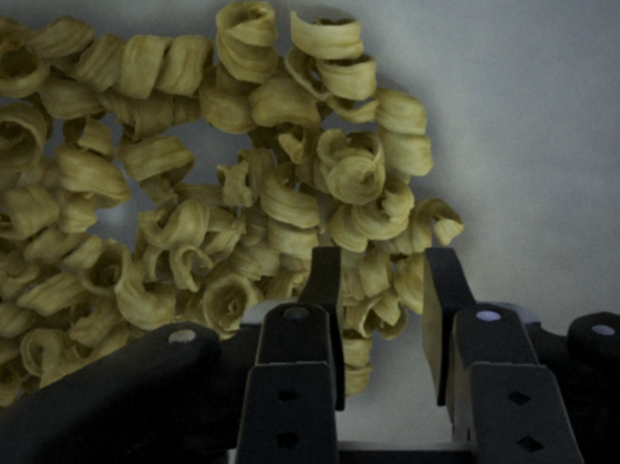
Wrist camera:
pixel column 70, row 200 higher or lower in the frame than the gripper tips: higher
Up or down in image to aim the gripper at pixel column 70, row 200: up
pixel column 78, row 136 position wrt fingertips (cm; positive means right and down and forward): (-9.0, -3.1, +4.1)
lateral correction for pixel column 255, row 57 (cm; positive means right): -3.5
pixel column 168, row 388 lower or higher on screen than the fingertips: lower
